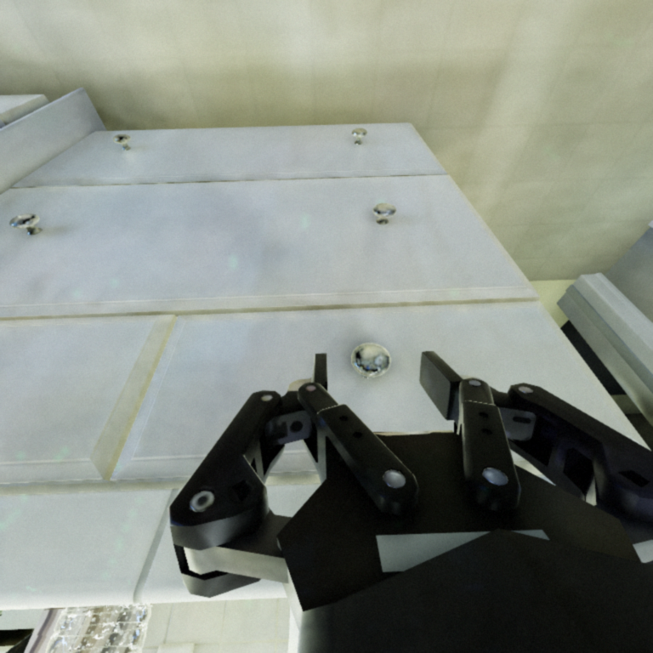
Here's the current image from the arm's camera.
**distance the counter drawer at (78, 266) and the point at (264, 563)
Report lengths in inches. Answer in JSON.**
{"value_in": 15.9}

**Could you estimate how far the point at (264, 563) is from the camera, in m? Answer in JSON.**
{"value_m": 0.067}

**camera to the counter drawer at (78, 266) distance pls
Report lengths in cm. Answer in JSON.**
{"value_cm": 33.0}

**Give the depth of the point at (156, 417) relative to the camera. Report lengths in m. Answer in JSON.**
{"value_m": 0.214}

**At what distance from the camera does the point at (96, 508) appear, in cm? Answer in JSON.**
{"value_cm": 17.0}

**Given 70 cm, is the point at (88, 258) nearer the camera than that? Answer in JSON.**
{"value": true}

